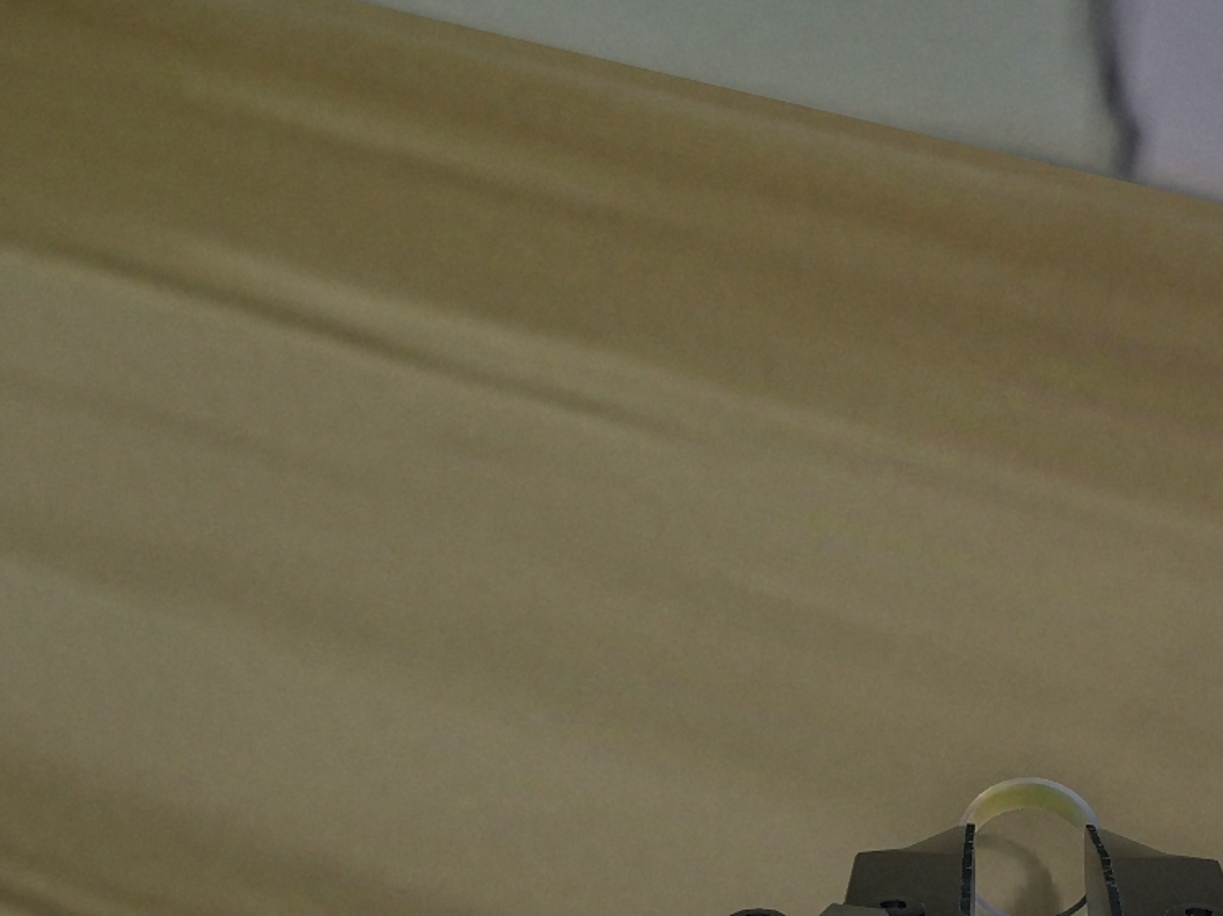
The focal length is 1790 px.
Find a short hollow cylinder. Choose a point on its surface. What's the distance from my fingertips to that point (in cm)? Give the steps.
Where the fingertips would meet: pixel (1029, 846), depth ≈ 23.7 cm
Short hollow cylinder: pixel (1073, 812), depth ≈ 24.0 cm
Forward = object depth - fingertip depth = 24.0 - 23.7 = 0.3 cm
Right of the fingertips ≈ 0.6 cm
Down from the fingertips ≈ -0.4 cm
Straight-line distance = sqrt(forward^2 + right^2 + down^2) = sqrt(0.3^2 + 0.6^2 + (-0.4)^2) = 0.8 cm
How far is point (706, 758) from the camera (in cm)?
27.5
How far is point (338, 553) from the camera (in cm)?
29.6
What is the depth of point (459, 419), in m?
0.307
